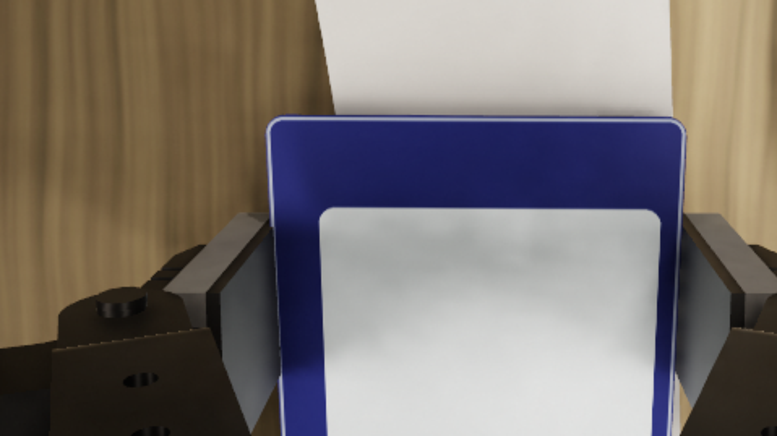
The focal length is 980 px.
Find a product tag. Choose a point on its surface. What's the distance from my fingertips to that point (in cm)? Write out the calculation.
Where the fingertips would meet: at (479, 284), depth: about 14.2 cm
Product tag: at (537, 292), depth: about 13.4 cm
Ahead = object depth - fingertip depth = 13.4 - 14.2 = -0.8 cm
Right of the fingertips: about 0.8 cm
Down from the fingertips: about -0.1 cm
Total distance = sqrt(ahead^2 + right^2 + down^2) = sqrt((-0.8)^2 + 0.8^2 + (-0.1)^2) = 1.1 cm
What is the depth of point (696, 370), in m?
0.124
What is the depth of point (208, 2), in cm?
16.1
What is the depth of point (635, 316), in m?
0.135
